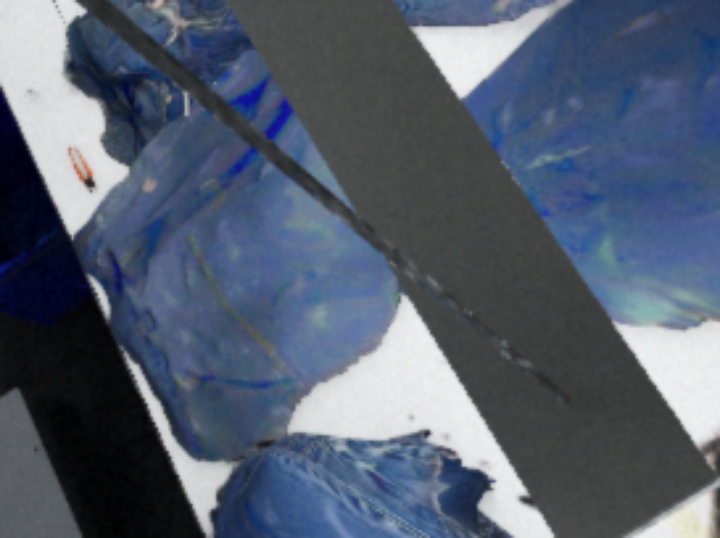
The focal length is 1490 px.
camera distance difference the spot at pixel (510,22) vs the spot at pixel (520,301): 110 cm.
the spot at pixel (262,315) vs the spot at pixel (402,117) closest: The spot at pixel (402,117).
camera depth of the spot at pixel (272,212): 247 cm.
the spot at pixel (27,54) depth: 272 cm.
